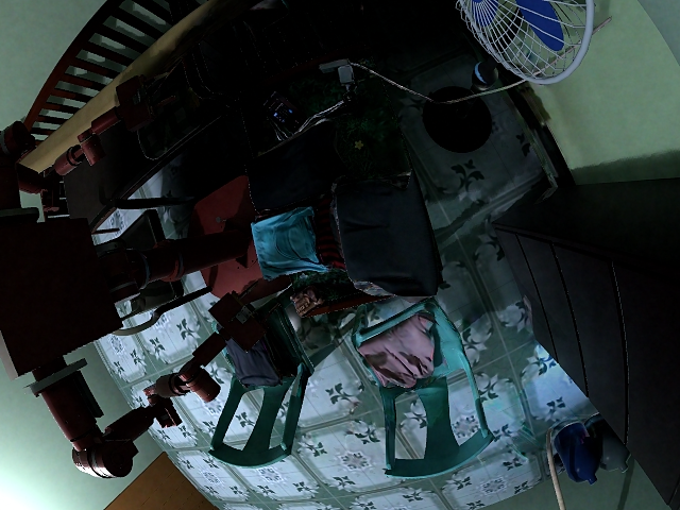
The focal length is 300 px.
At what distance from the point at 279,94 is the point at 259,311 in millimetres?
804

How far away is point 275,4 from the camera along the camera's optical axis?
0.89m

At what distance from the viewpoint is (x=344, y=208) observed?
753mm

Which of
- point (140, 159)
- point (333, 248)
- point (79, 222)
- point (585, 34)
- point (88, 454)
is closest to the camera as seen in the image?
point (585, 34)

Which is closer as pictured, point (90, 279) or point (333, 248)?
point (90, 279)

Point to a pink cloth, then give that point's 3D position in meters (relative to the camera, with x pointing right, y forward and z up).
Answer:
(414, 336), at (0.268, 1.004, -0.290)

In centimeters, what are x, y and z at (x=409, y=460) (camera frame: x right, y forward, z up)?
(23.0, 79.1, -67.8)

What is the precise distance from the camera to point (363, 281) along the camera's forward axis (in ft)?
2.58

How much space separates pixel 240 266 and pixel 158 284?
0.43 m

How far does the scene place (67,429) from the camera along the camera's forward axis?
34.0 cm

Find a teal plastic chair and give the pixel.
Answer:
[446, 458]

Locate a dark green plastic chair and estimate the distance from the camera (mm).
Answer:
(278,322), 1127 mm

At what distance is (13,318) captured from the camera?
0.951 feet

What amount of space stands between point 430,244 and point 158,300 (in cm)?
124.6

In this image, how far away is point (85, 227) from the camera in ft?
1.71

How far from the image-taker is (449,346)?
1.01m

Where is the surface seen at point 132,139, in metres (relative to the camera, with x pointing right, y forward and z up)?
(-1.029, 1.131, 0.571)

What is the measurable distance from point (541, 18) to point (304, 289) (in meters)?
0.95

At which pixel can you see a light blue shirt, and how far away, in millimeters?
[276,240], 895 millimeters

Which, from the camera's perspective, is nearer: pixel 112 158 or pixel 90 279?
pixel 90 279

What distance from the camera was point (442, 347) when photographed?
3.360 feet
